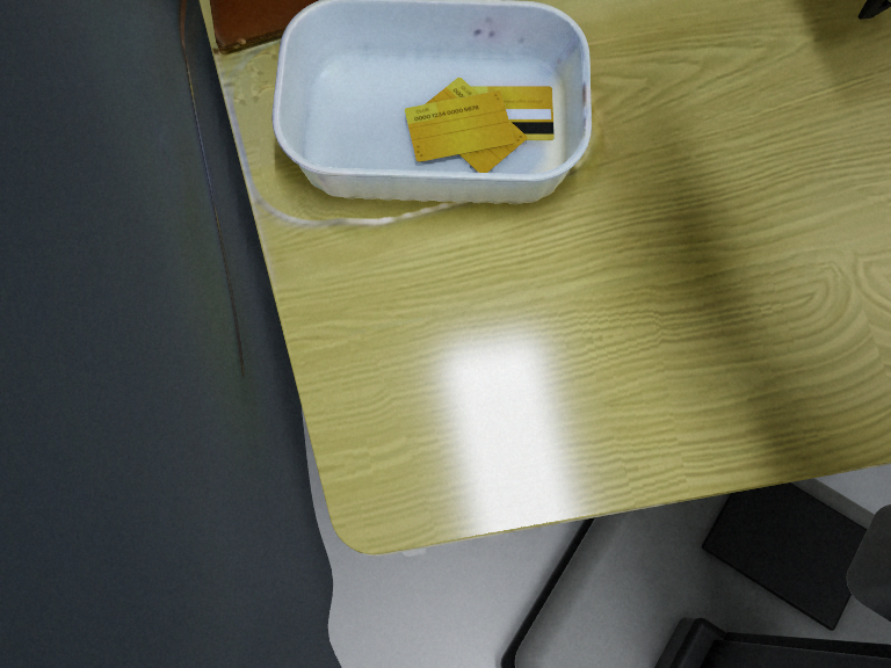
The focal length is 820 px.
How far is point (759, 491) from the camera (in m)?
1.160
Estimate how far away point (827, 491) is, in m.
1.175
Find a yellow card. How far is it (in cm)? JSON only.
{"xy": [529, 111], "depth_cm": 72.1}
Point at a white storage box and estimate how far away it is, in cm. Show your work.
Location: (357, 100)
Edges: (273, 102), (590, 102)
Size in pixels = 590 − 273 = 317 px
True size ≈ 25.6 cm
Depth = focal length × true size / size in pixels = 820 × 25.6 / 317 = 66.2 cm
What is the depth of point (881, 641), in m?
1.103
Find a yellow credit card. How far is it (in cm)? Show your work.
Location: (440, 129)
Edges: (410, 135), (507, 116)
Size in pixels = √((507 − 410)² + (135 − 116)²) = 99 px
True size ≈ 8.6 cm
Depth = focal length × true size / size in pixels = 820 × 8.6 / 99 = 71.2 cm
